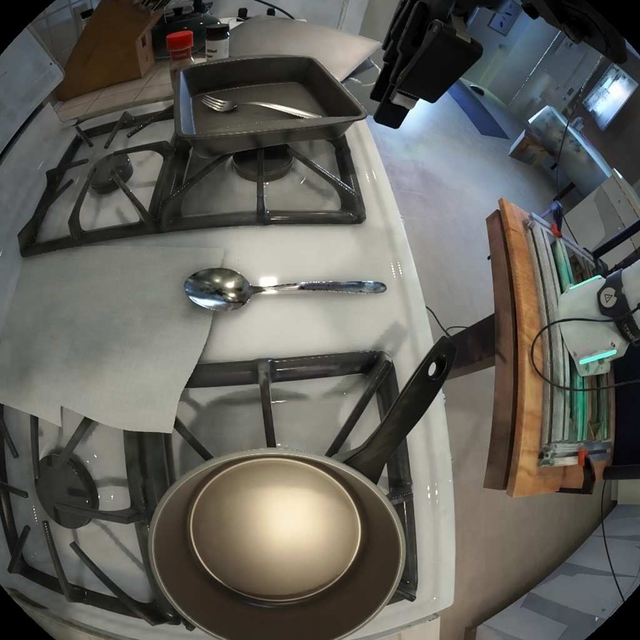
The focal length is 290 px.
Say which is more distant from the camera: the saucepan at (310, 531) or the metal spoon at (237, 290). The metal spoon
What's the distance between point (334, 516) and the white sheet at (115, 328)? 24.5 centimeters
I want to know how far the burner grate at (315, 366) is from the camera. 24.1 centimeters
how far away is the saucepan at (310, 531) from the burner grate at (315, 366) 13.7 centimeters
